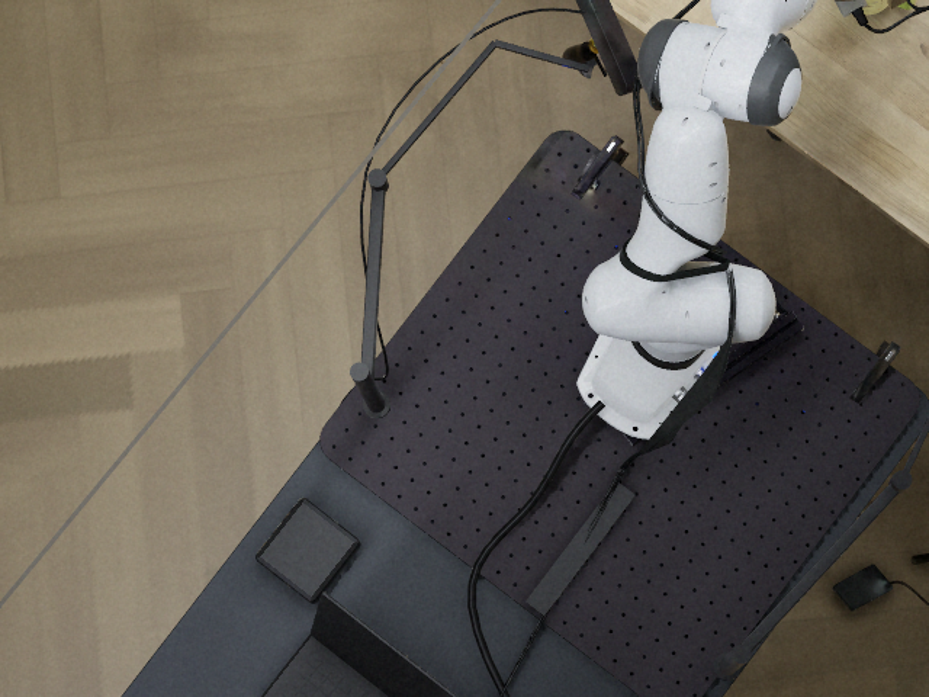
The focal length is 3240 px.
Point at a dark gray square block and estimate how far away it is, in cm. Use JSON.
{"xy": [286, 553], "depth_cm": 464.1}
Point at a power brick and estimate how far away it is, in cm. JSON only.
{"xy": [851, 593], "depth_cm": 541.7}
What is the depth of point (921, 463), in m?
5.47
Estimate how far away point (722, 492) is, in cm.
466.4
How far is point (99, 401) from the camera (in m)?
5.54
